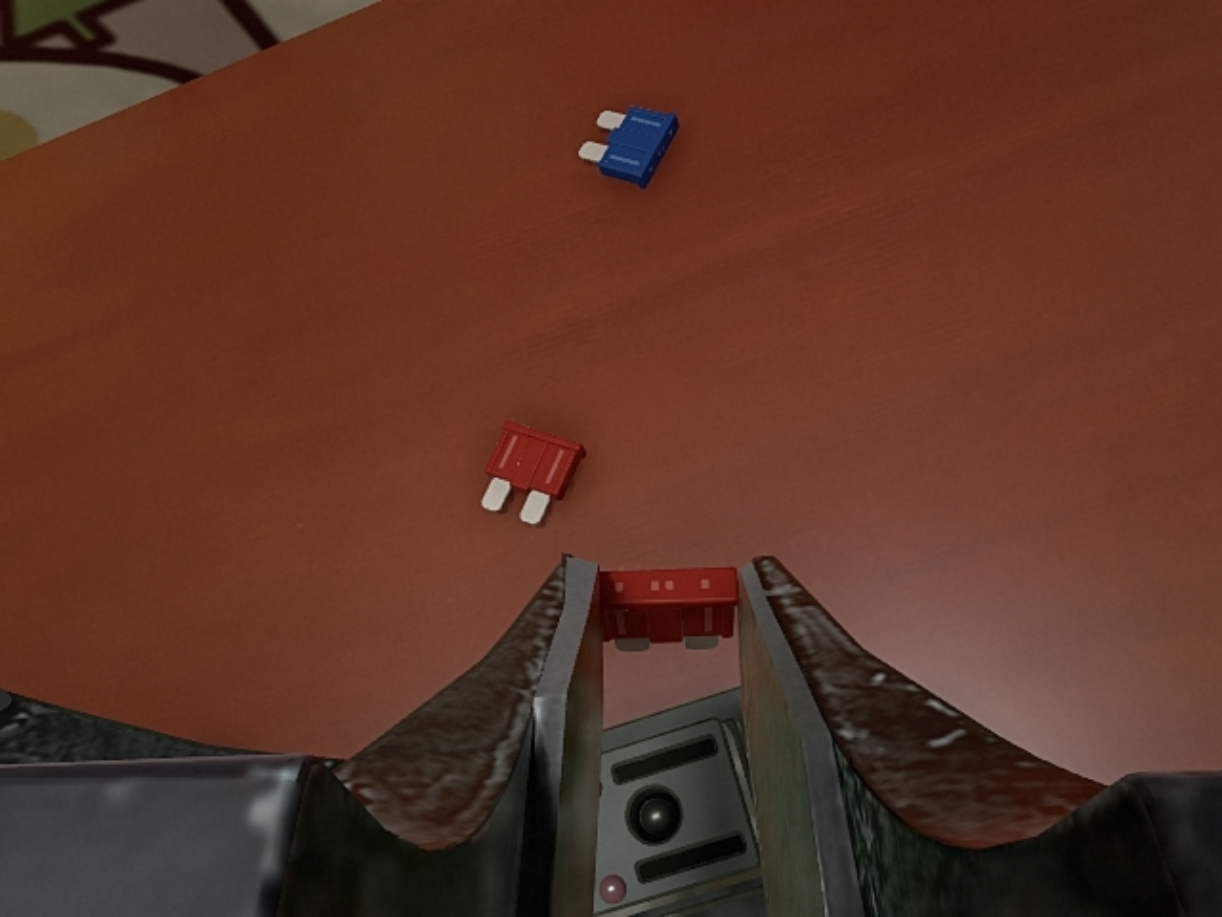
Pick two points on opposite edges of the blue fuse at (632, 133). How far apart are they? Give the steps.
Actual size ≈ 1.9 cm
Edge pixels: (609, 176), (646, 108)
Size in pixels = √((646 - 609)² + (176 - 108)²) = 77 px
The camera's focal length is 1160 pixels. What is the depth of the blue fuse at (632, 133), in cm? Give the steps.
Depth = focal length · actual size / size in pixels = 1160 · 1.9 / 77 = 28.6 cm
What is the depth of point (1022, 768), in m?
0.079
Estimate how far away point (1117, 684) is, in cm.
20.5
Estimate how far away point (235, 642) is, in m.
0.253
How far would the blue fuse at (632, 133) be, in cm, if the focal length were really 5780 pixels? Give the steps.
Depth = focal length · actual size / size in pixels = 5780 · 1.9 / 77 = 142.6 cm
